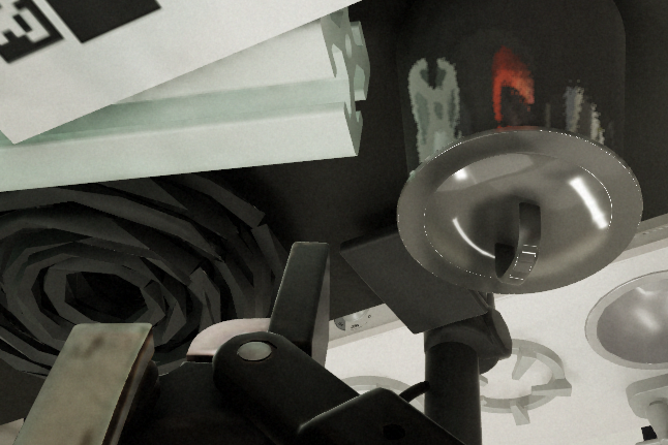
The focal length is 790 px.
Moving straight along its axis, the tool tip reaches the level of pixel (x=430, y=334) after 111 millimetres.
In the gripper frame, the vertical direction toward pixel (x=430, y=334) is down.
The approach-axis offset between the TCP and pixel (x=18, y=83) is 13 millimetres.
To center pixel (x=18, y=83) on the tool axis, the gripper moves 111 millimetres left and 37 millimetres up.
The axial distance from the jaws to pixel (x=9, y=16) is 7 millimetres.
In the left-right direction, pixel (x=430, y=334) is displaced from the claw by 17 millimetres left.
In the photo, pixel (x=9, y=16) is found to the left of the gripper.
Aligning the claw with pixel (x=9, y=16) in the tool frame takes 108 millimetres left and 52 millimetres up.
